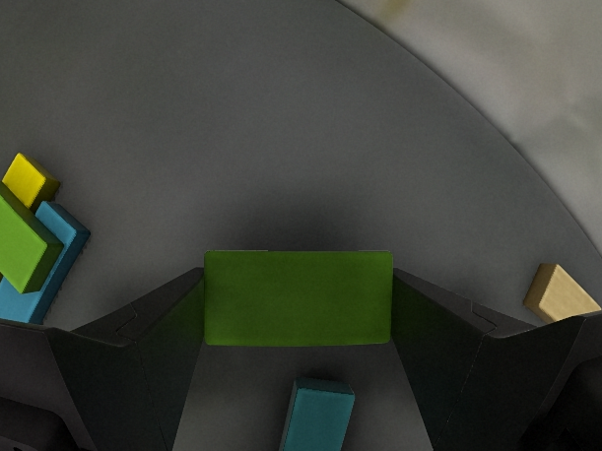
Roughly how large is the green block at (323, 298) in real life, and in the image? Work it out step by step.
Physical size ≈ 5.5 cm
Edges: (203, 298), (392, 298)
Apparent size = 392 - 203 = 189 px
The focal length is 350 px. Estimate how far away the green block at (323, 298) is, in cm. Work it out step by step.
Distance from the camera = focal length × physical size / apparent size = 350 × 5.5 / 189 = 10.2 cm
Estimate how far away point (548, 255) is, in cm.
16.0
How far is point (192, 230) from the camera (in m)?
0.16
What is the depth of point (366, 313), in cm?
9.8
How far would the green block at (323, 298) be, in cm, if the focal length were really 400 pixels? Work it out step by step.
Distance from the camera = focal length × physical size / apparent size = 400 × 5.5 / 189 = 11.6 cm
